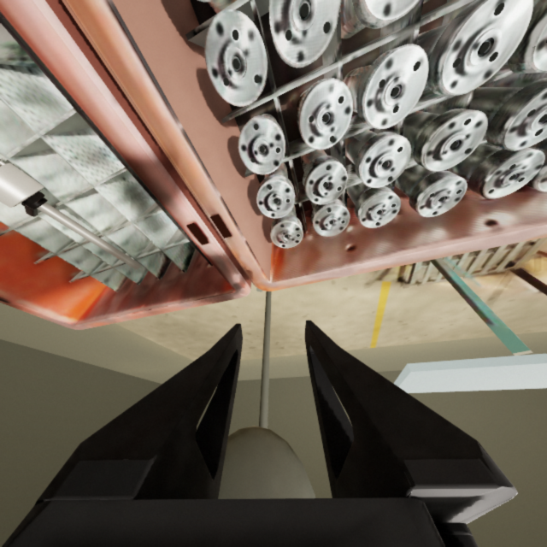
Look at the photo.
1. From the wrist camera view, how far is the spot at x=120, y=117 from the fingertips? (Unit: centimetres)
About 14.5 centimetres from the spot at x=120, y=117.
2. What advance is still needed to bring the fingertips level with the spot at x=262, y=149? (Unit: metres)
0.075 metres along the approach axis.
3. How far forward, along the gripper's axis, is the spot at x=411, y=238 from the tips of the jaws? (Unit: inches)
The spot at x=411, y=238: 3.2 inches.
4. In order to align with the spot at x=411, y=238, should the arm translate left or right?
It's right for the spot at x=411, y=238.
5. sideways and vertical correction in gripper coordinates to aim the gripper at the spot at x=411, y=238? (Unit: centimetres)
It's 13.3 centimetres right and 3.7 centimetres up.
